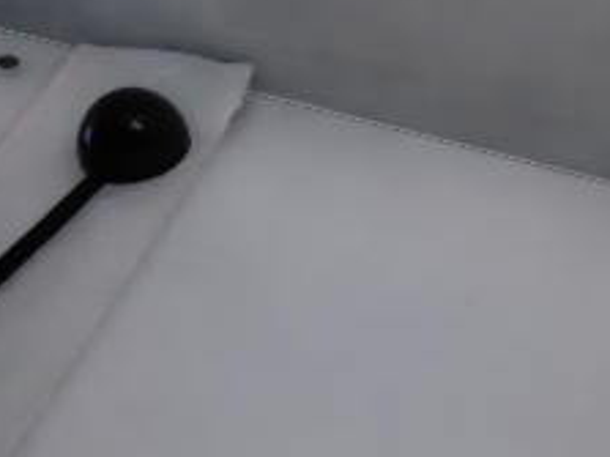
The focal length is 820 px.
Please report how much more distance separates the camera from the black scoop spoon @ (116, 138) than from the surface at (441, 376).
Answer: 2 inches behind.
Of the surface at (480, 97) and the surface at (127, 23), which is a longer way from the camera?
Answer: The surface at (127, 23) is the more distant one.
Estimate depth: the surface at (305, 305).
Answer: The depth is 10 inches.
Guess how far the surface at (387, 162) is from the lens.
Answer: Maybe 12 inches.
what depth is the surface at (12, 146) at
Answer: Estimated at 13 inches.
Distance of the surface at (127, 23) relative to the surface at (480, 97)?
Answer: That's roughly 6 inches.
